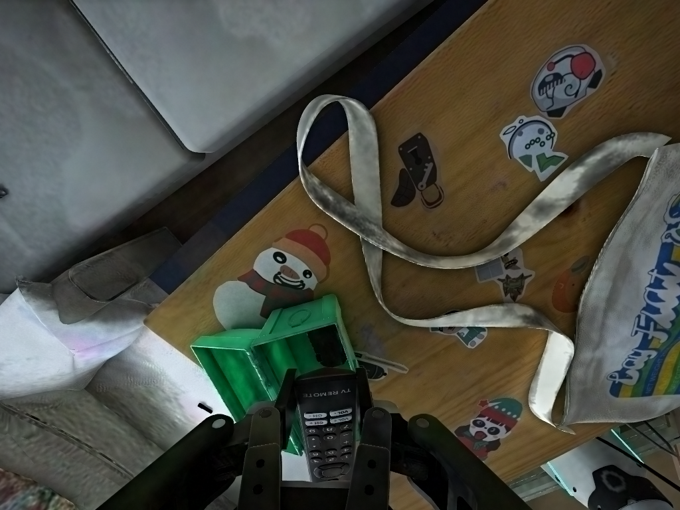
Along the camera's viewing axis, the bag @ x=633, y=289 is 29 centimeters out.
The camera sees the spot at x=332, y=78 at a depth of 104 centimeters.
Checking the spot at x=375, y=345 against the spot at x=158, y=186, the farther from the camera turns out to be the spot at x=158, y=186.
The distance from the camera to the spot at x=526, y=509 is 8 centimeters.
